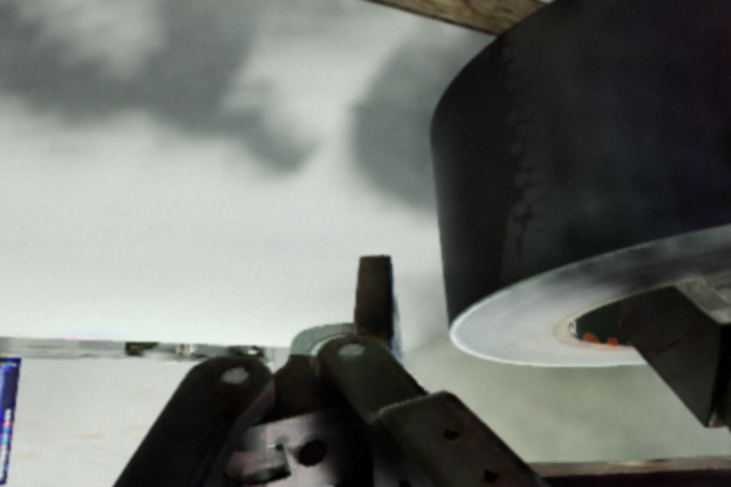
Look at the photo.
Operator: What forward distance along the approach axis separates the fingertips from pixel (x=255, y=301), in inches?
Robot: Close to 5.0 in.
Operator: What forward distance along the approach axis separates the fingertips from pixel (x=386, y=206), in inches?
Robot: Close to 2.0 in.
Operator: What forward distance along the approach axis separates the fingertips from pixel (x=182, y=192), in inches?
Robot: Close to 1.5 in.
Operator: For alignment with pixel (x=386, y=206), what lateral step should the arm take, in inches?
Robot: That's 1.0 in left.
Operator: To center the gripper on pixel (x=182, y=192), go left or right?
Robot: Left, I think.
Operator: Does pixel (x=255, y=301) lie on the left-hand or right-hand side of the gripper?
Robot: It's left for pixel (x=255, y=301).
